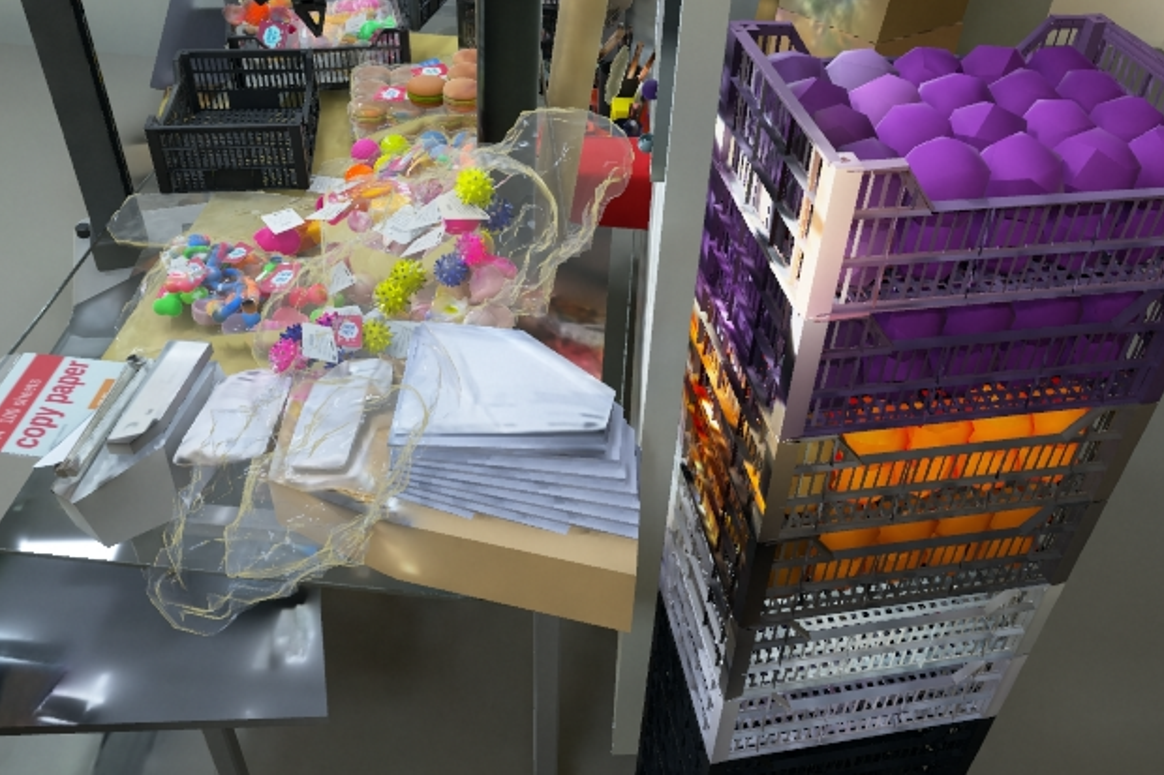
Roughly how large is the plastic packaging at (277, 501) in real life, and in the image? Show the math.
Actual span ≈ 40.4 cm
Opposite edges: (196, 634), (390, 319)
Span in the image = √((390 − 196)² + (634 − 319)²) = 370 px
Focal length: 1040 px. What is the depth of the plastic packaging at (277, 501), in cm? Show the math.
Distance from the camera = focal length × actual span / span in the image = 1040 × 40.4 / 370 = 113.6 cm
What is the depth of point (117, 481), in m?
1.326
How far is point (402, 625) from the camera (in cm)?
219.6
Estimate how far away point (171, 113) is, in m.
2.087
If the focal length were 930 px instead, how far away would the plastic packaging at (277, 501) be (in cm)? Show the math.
Distance from the camera = focal length × actual span / span in the image = 930 × 40.4 / 370 = 101.5 cm
